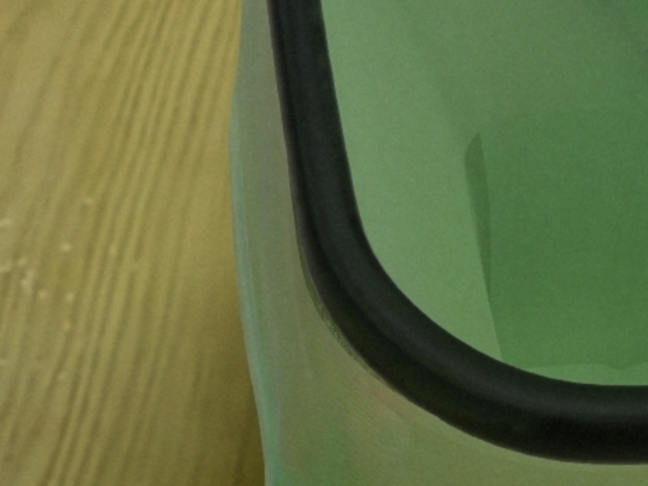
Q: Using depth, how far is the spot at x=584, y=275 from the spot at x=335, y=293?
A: 241 millimeters
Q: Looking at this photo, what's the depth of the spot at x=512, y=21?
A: 422 millimeters
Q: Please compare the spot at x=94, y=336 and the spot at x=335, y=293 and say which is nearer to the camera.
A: the spot at x=335, y=293
